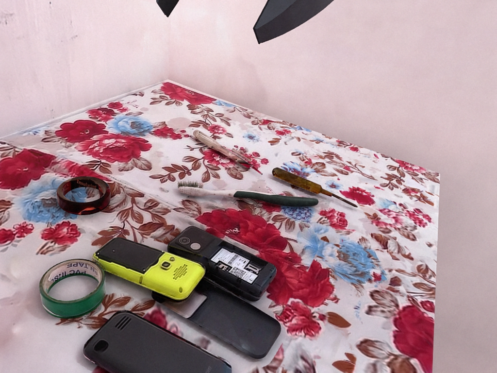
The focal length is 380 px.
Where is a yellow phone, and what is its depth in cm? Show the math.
Position in the image: (125, 264)
Edges: (96, 250), (197, 284)
Size in the image = sqrt((197 - 96)**2 + (284 - 250)**2) = 107 px
Actual size ~ 10.4 cm
Depth = focal length * actual size / size in the image = 380 * 10.4 / 107 = 36.9 cm
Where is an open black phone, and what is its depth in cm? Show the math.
Position in the image: (225, 262)
Edges: (178, 235), (268, 286)
Size in the image = sqrt((268 - 178)**2 + (286 - 235)**2) = 103 px
Actual size ~ 11.0 cm
Depth = focal length * actual size / size in the image = 380 * 11.0 / 103 = 40.6 cm
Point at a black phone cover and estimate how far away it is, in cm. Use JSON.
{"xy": [240, 331], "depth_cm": 31.6}
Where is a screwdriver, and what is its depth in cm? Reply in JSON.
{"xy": [201, 138], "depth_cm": 60.3}
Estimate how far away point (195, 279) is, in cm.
34.0
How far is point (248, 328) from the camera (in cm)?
32.1
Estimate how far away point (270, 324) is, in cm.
32.7
